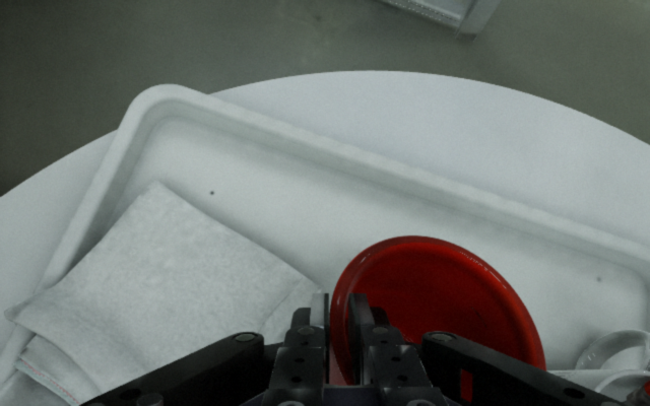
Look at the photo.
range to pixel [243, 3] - 1348 mm
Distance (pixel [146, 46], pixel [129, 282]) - 1103 mm
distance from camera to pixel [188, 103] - 361 mm
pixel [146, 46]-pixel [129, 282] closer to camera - pixel [129, 282]
